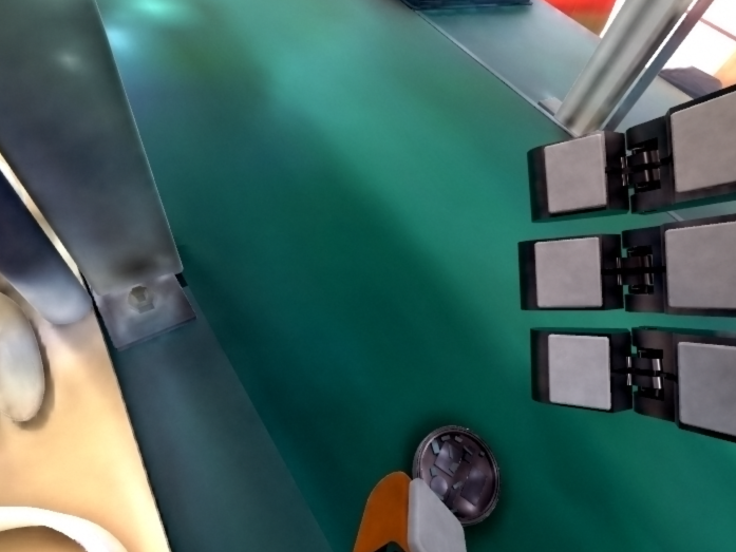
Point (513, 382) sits 205 millimetres from the camera.
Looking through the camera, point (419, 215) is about 272 millimetres away.
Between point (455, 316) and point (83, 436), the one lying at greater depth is point (455, 316).
